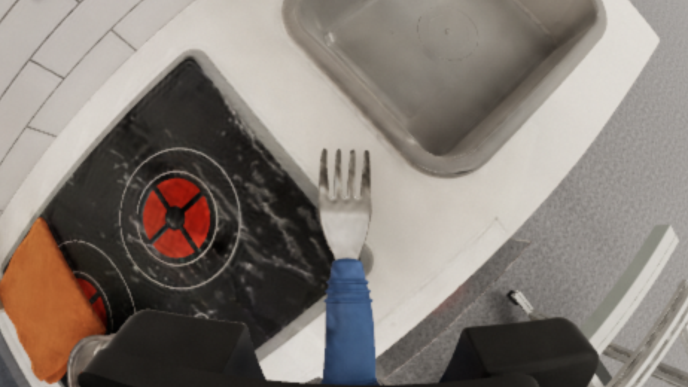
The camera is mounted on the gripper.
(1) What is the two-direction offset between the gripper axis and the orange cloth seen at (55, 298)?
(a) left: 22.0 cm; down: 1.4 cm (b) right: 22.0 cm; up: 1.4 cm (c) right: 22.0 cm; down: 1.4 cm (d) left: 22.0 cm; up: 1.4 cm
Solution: a
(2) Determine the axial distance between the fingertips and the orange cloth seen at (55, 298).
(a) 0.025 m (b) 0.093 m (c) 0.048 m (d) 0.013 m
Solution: c
